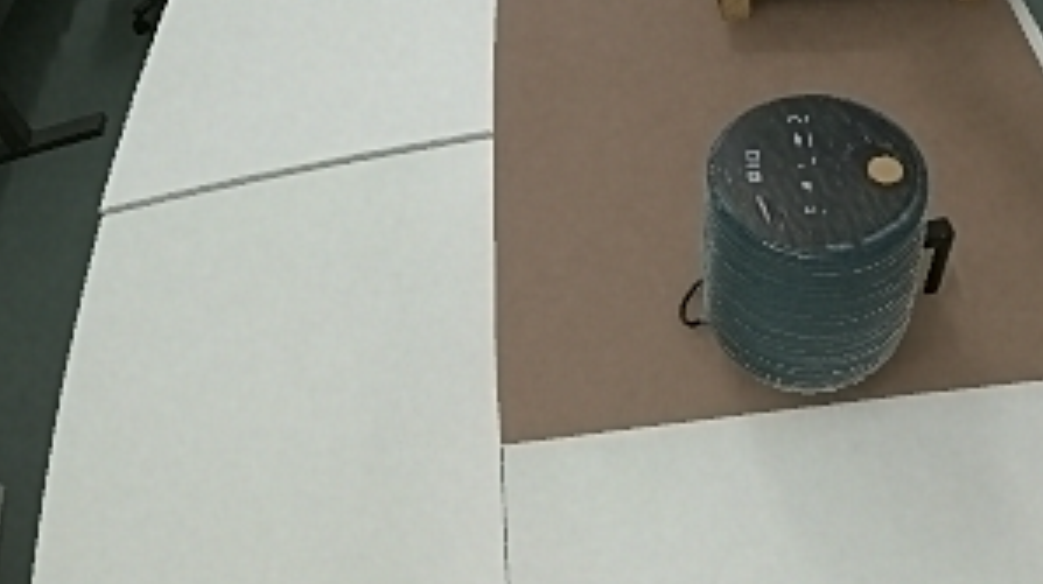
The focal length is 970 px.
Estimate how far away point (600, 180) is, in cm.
123.5
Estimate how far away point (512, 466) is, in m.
1.052
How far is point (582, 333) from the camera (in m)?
1.125
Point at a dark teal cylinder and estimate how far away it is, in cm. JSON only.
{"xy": [841, 232], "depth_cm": 84.3}
